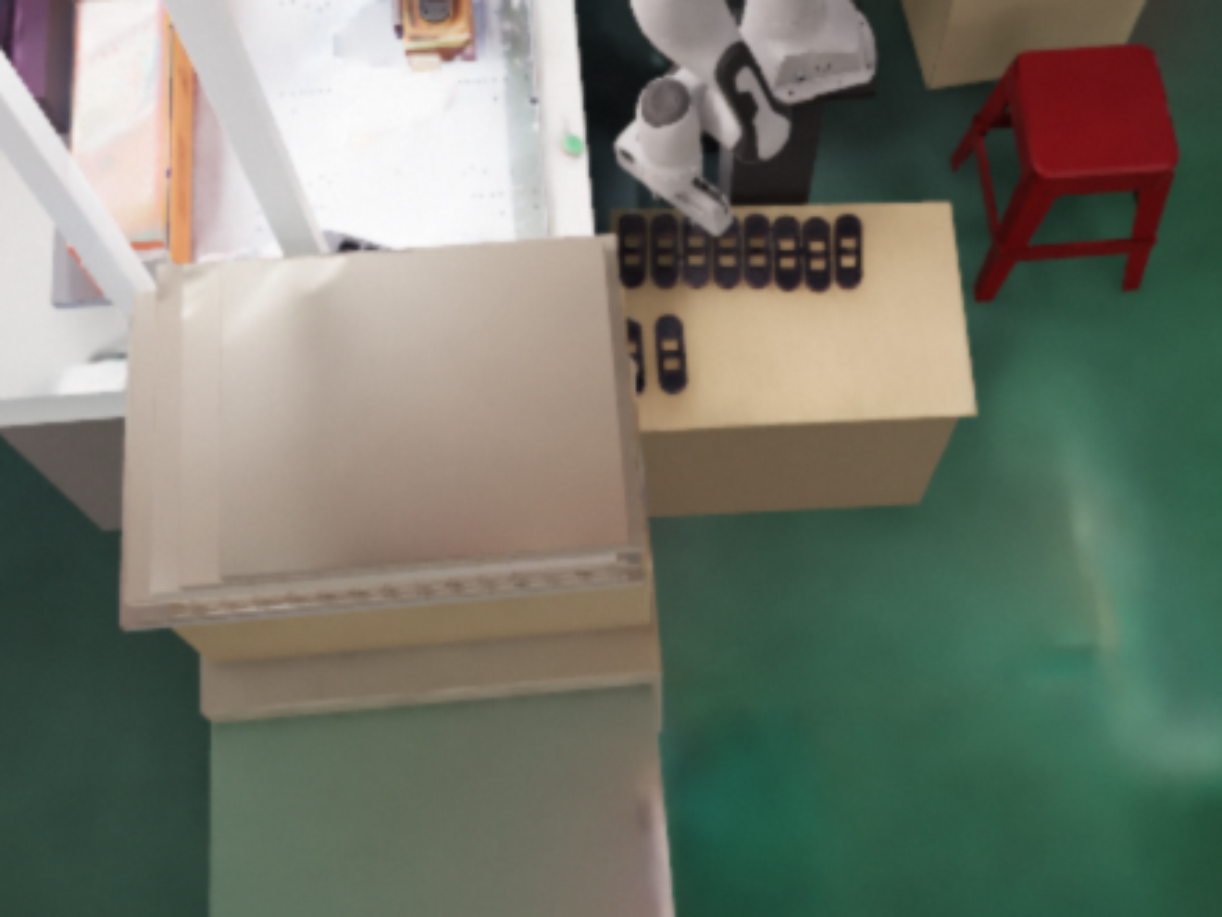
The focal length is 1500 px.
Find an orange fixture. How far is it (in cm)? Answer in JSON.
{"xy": [437, 48], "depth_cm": 217.1}
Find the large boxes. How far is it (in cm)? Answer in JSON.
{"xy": [606, 654], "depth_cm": 193.9}
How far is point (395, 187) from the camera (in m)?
2.133
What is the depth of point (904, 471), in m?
2.689
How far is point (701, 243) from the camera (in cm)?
249.4
